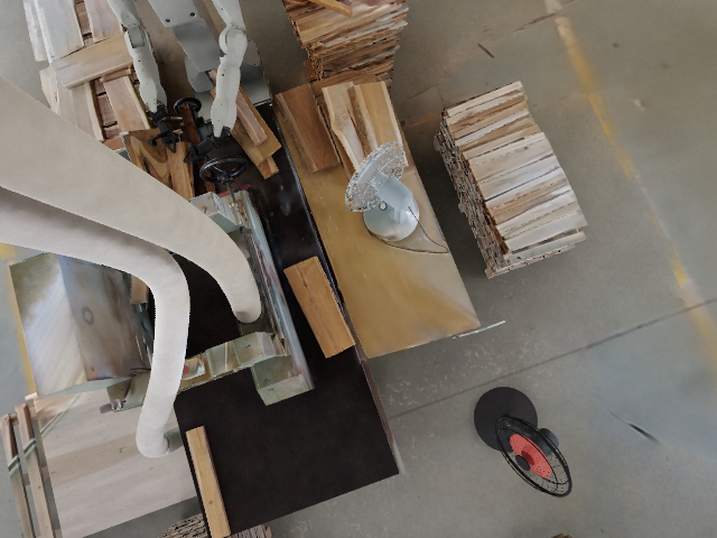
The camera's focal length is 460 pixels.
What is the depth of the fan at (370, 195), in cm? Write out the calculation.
Real size ≈ 26.1 cm
Opposite edges: (346, 202), (407, 187)
Size in pixels = √((407 - 346)² + (202 - 187)²) = 63 px
Depth = focal length · real size / size in pixels = 460 · 26.1 / 63 = 190.6 cm
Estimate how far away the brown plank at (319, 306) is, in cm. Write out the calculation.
Real size ≈ 46.8 cm
Opposite edges: (300, 262), (340, 351)
Size in pixels = √((340 - 300)² + (351 - 262)²) = 98 px
Depth = focal length · real size / size in pixels = 460 · 46.8 / 98 = 219.7 cm
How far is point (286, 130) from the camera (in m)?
2.401
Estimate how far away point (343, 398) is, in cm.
214.5
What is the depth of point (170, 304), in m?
1.437
